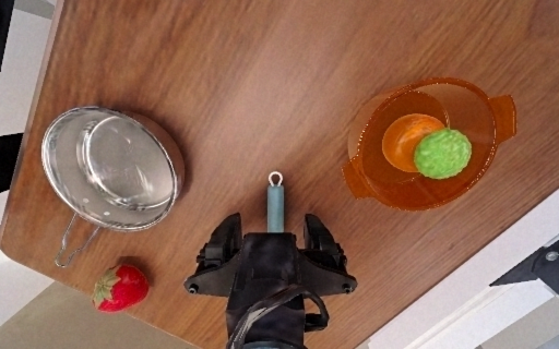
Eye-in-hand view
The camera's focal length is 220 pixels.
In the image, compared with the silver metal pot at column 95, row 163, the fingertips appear lower.
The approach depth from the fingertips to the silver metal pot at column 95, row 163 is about 1.5 cm.
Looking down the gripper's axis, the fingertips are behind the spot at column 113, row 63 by 1.5 cm.
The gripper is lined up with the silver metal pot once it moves 15.1 cm left and 5.1 cm up.
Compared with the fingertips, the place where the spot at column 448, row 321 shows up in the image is lower.
